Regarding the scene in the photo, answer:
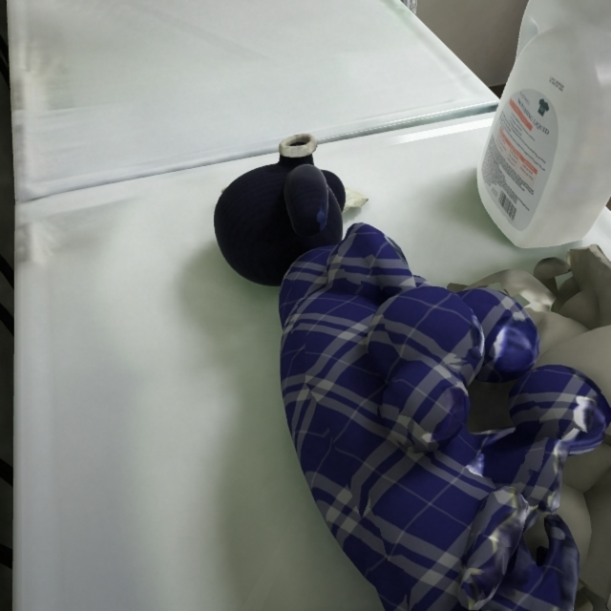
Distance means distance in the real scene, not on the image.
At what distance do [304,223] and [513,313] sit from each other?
0.18m

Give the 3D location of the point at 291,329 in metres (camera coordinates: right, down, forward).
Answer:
(-0.011, 0.019, 0.459)

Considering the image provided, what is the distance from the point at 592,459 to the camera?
41.7 cm

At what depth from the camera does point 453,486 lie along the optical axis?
35.1 cm

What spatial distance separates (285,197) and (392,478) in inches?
10.74

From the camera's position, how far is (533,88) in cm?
56.5

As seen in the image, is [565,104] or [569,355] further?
[565,104]

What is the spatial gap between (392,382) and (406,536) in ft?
0.29

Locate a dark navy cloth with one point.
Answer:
(253, 238)

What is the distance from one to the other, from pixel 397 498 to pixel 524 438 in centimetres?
9.2

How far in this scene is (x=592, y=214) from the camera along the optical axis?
0.61 meters

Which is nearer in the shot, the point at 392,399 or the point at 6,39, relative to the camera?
the point at 392,399

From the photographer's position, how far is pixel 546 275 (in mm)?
564

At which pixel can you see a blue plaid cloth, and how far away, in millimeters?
[370,326], 402 millimeters

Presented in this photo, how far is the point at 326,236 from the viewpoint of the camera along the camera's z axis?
0.57 m

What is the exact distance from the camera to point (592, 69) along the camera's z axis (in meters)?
0.51

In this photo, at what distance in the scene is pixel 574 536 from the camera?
40.2cm

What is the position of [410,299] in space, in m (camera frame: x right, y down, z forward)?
(0.068, -0.004, 0.391)

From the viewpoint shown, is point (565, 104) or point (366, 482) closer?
point (366, 482)
